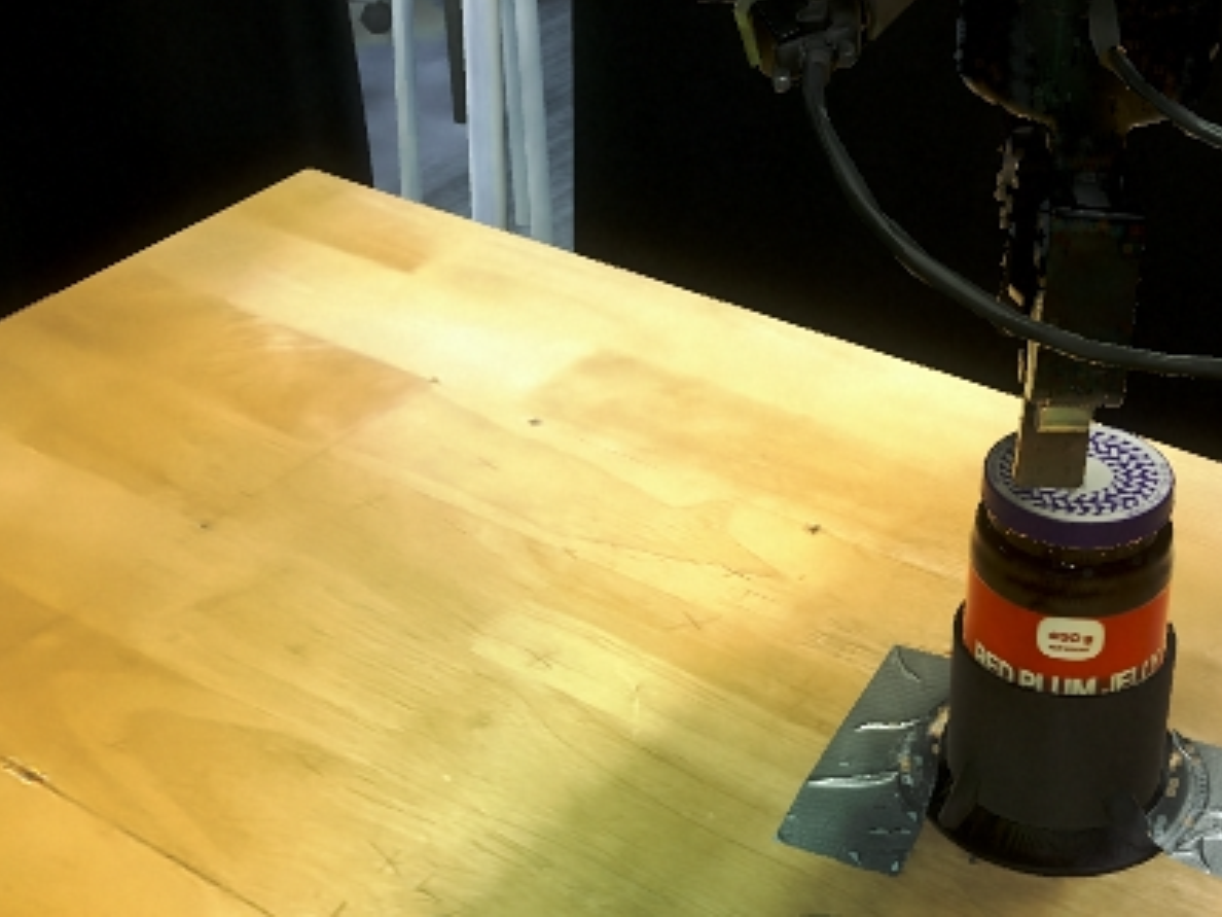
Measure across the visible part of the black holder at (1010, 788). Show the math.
Real span ≈ 8.7 cm
Opposite edges: (944, 731), (1172, 758)
Span in the image = sqrt((1172 - 944)^2 + (758 - 731)^2) = 230 px
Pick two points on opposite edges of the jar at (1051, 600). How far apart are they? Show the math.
Real span ≈ 6.9 cm
Opposite edges: (966, 592), (1168, 612)
Span in the image = sqrt((1168 - 966)^2 + (612 - 592)^2) = 203 px
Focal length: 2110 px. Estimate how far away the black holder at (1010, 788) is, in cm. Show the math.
Depth = focal length * real span / span in the image = 2110 * 8.7 / 230 = 79.8 cm
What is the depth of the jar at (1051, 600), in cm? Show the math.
Depth = focal length * real span / span in the image = 2110 * 6.9 / 203 = 71.7 cm
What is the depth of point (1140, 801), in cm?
75.5
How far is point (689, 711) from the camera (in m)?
0.82
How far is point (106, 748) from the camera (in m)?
0.81
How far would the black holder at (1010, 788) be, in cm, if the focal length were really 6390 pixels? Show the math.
Depth = focal length * real span / span in the image = 6390 * 8.7 / 230 = 241.7 cm
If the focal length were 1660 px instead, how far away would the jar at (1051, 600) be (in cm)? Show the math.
Depth = focal length * real span / span in the image = 1660 * 6.9 / 203 = 56.4 cm
